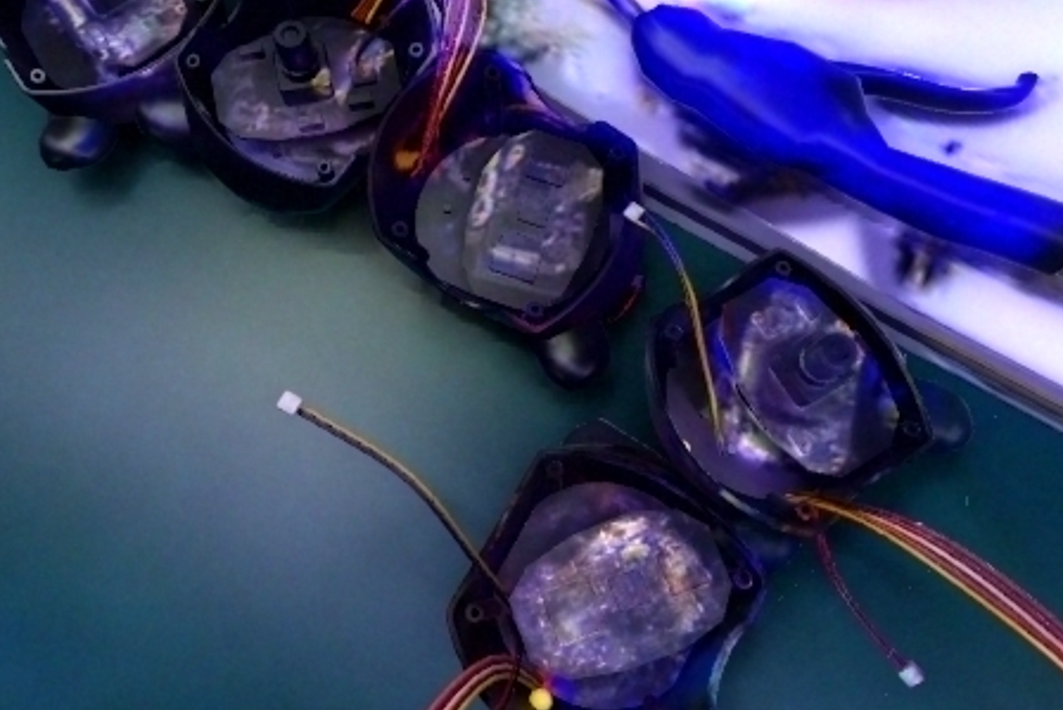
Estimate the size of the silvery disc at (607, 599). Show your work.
Real span ≈ 6.4 cm
Edge pixels: (519, 635), (718, 555)
Span in pixels = √((718 - 519)² + (635 - 555)²) = 214 px
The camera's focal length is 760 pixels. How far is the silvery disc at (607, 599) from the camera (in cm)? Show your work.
Depth = focal length × real span / span in pixels = 760 × 6.4 / 214 = 22.7 cm
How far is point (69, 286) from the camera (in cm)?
28.0
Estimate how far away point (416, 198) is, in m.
0.274
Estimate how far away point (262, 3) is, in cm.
27.7
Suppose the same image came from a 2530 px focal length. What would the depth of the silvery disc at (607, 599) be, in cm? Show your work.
Depth = focal length × real span / span in pixels = 2530 × 6.4 / 214 = 75.7 cm
